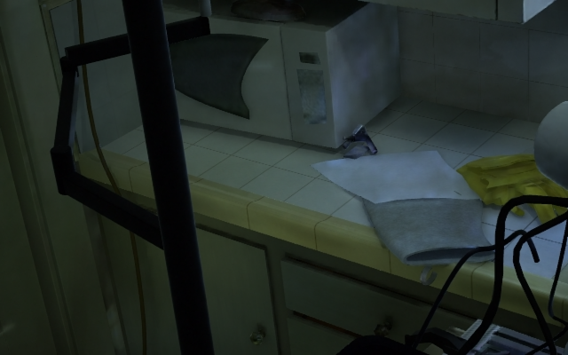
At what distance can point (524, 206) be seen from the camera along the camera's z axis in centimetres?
192.8

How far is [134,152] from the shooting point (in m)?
2.290

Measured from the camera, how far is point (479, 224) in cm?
186.5

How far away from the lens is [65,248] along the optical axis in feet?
7.536

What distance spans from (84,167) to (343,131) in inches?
21.99

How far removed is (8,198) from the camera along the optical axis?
2222 mm

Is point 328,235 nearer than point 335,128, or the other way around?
point 328,235

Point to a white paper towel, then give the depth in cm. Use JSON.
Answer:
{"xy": [430, 176], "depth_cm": 203.5}

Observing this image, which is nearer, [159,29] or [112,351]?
[159,29]

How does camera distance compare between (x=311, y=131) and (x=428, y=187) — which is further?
(x=311, y=131)

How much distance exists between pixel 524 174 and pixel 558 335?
71.0 centimetres

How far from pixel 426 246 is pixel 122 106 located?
87.6 cm

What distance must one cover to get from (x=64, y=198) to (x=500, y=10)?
1004 mm

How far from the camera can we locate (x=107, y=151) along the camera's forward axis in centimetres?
229.4

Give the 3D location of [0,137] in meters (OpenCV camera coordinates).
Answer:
(-0.573, -0.082, 2.171)

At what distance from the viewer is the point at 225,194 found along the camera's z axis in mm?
2055

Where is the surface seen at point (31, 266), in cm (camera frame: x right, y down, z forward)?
(-54.3, 19.2, 231.3)

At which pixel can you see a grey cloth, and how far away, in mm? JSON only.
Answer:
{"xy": [460, 225], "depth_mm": 1846}

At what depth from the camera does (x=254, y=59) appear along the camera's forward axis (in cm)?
217.6
